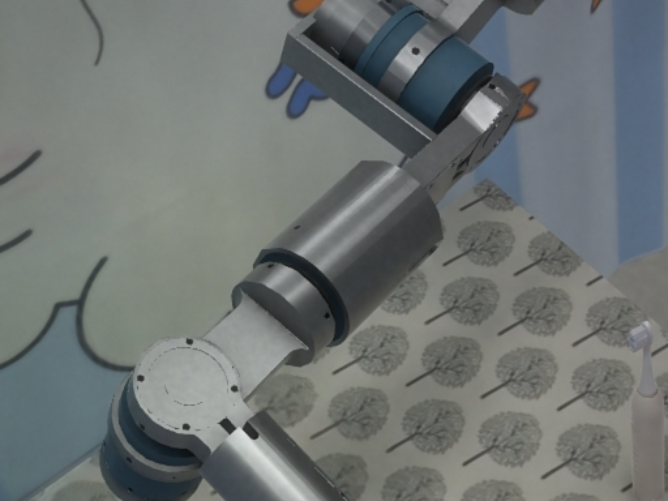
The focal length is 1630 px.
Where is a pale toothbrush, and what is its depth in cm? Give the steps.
Pixel: (645, 444)
Edges: (631, 444), (663, 443)
Size in pixels = sqrt((663 - 631)^2 + (444 - 443)^2) = 32 px
True size: about 2.3 cm
Distance = focal length * true size / size in pixels = 1630 * 2.3 / 32 = 117.2 cm
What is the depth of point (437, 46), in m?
1.038
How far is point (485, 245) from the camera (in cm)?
143.8
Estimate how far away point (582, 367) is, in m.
1.342
